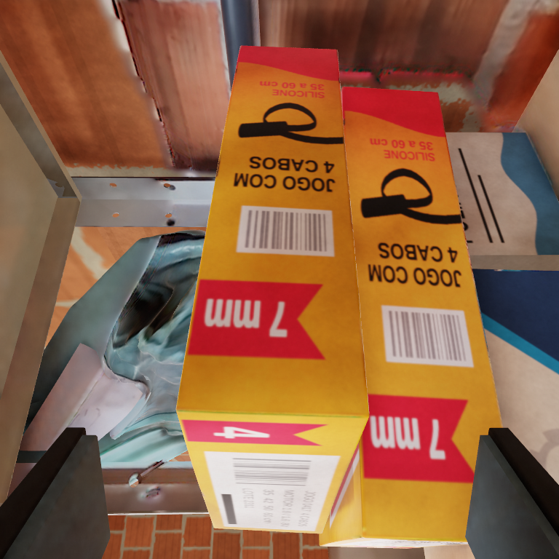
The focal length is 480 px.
(1) From the camera's point of view, which is nearer: the large yellow box at x=306, y=414 or point x=175, y=262? Use a full sentence.
Solution: In the comparison between the large yellow box at x=306, y=414 and point x=175, y=262, the closer to the camera is the large yellow box at x=306, y=414.
(2) distance point x=365, y=101 and the large yellow box at x=306, y=414
Use a full sentence.
Solution: The estimated distance from the large yellow box at x=306, y=414 to point x=365, y=101 is 18.4 centimetres.
(3) Work out how far point x=242, y=369 is from the camera's viewpoint. Use a full sentence.
Solution: The distance between the lens and point x=242, y=369 is 14.0 centimetres.
(4) How far does point x=246, y=512 sit from point x=280, y=196? Use a full sentence.
Solution: A straight line from point x=280, y=196 to point x=246, y=512 would be 13.8 centimetres long.
(5) farther from camera: point x=280, y=196 than point x=365, y=101?
Solution: No.
